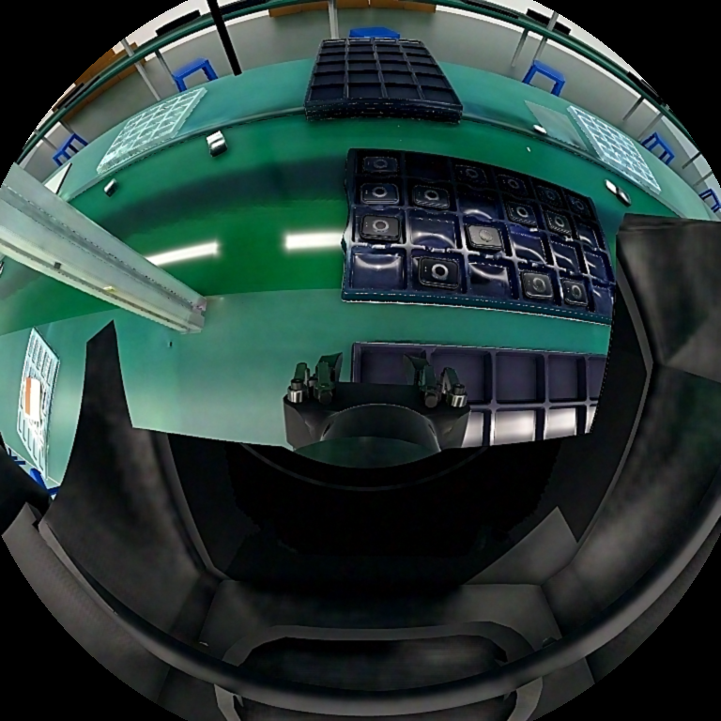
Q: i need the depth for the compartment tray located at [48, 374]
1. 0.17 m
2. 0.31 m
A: 2.
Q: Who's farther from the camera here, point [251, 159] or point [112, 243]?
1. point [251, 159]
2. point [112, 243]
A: 1.
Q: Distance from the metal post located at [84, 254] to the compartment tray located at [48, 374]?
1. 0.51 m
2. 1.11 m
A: 1.
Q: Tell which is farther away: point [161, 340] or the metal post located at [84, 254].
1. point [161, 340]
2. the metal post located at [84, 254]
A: 1.
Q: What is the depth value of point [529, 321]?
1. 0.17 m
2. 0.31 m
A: 2.
